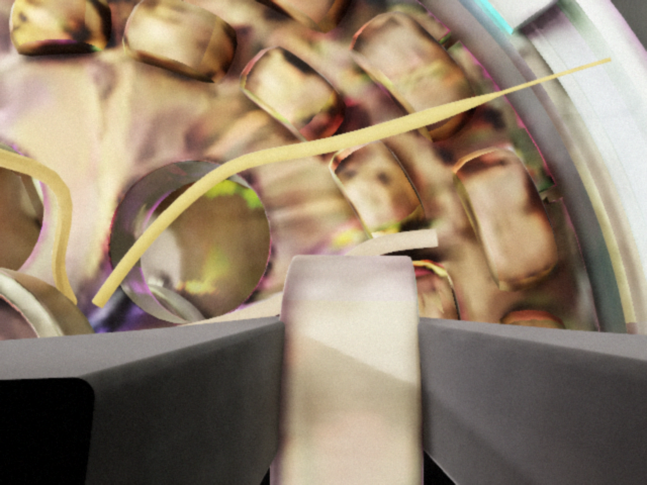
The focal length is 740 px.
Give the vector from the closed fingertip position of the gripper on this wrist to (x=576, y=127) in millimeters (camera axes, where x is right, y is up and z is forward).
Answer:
(32, 30, 24)

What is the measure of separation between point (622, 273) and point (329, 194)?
0.144 feet

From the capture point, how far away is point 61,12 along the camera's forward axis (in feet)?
0.384

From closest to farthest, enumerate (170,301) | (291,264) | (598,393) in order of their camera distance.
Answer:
(598,393), (291,264), (170,301)

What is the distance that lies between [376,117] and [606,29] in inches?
1.38

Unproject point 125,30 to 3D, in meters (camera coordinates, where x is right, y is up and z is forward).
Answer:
(-0.032, 0.034, 0.118)

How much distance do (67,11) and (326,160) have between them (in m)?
0.048

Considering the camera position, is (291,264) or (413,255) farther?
(413,255)

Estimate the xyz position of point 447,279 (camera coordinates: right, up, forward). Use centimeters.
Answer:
(1.8, -0.5, 10.8)

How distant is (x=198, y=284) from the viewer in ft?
0.488

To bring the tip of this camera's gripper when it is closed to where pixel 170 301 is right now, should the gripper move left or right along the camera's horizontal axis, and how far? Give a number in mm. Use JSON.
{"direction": "left", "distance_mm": 30}

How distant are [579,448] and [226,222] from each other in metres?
0.126

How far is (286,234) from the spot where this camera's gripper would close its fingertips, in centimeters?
4.2

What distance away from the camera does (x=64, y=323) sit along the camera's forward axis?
0.291ft

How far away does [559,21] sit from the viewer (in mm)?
102

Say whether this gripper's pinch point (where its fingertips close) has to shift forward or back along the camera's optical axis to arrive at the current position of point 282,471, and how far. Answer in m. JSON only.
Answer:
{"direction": "back", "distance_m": 0.023}

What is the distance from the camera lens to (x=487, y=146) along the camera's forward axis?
0.113 m

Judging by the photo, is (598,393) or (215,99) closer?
(598,393)

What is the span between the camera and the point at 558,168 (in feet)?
0.355

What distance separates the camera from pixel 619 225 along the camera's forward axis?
97 millimetres

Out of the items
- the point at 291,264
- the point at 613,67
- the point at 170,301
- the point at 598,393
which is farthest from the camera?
the point at 170,301

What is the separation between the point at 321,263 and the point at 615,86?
0.190 ft

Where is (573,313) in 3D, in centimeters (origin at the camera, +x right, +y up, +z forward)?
(3.7, -1.1, 10.9)

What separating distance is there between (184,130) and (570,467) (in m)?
0.100

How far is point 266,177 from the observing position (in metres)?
0.116

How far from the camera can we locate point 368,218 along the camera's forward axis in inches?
4.28

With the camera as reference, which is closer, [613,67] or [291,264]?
[291,264]
